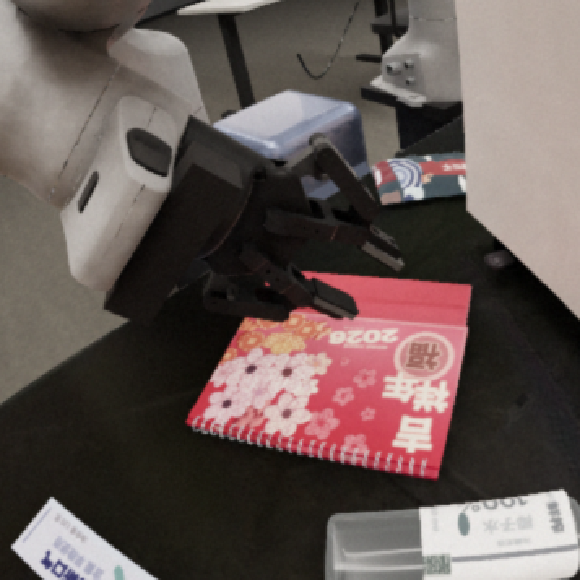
How far is the surface at (205,143) from me, looking through this camera? In centimetres, please. No need to be exact. Use a full sentence.
Answer:
The camera is separated from the surface at (205,143) by 27 cm.
Tell me: the clear bottle located at (493,558) or the red desk calendar located at (361,400), which is nearer the camera? Use a full sentence.
Answer:
Weighing the clear bottle located at (493,558) against the red desk calendar located at (361,400) for camera distance, the nearer is the clear bottle.
Depth of the surface at (218,499) from the viewer? In centimetres, please. No need to be exact. Use a full sentence.
Answer:
The surface at (218,499) has a depth from the camera of 37 cm.
What's the difference between how far the surface at (395,400) is and how far the blue toothpaste box located at (60,551) is from the camera? In centimetres, please. No need to be exact. Use a full sentence.
Answer:
The distance from the camera to the surface at (395,400) exceeds that to the blue toothpaste box located at (60,551) by 8 cm.
